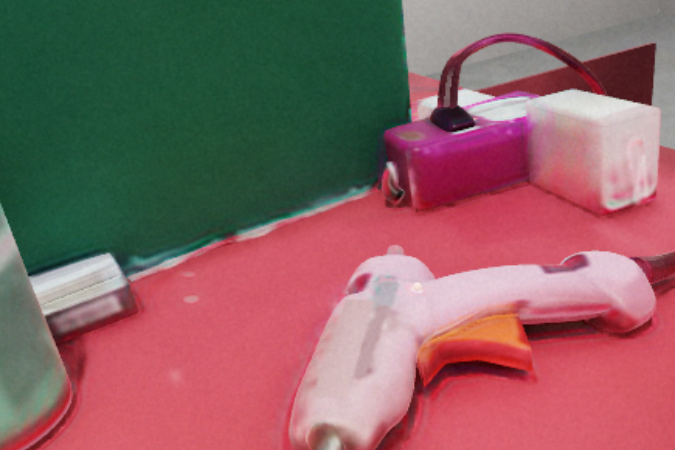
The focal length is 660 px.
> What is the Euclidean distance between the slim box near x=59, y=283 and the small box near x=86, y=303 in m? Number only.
0.019
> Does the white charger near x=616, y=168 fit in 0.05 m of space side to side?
No
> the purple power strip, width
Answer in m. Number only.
0.048
